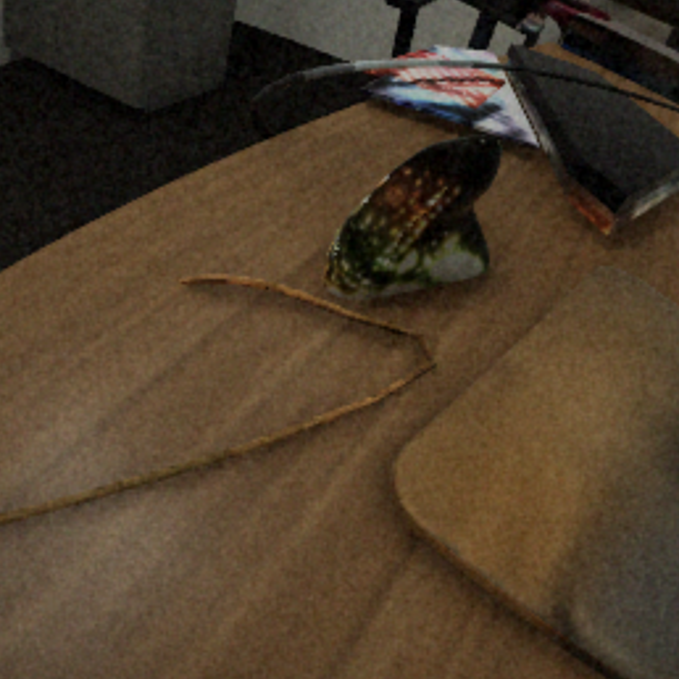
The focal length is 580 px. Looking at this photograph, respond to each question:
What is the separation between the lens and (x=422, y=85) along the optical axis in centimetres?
43.4

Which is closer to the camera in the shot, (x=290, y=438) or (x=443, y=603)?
(x=443, y=603)

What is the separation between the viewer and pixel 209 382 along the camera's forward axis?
0.198m

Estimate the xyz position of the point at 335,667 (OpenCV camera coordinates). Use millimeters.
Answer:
(-4, 87, 137)

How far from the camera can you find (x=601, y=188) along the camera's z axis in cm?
32.9

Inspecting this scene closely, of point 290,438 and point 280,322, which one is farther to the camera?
point 280,322

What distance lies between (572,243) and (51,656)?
32.6 centimetres

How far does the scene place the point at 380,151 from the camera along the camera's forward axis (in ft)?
1.167

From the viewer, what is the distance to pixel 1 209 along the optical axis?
1358 mm

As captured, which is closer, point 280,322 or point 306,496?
point 306,496

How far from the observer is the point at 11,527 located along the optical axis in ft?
0.473

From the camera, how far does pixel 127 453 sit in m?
0.171

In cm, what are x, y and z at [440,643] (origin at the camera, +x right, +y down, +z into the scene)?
(2.6, 8.6, 14.6)

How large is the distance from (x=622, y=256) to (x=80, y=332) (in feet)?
0.997

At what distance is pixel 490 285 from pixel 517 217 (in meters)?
0.082

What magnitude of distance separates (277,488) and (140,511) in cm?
4.3

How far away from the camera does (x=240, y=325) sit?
221 millimetres
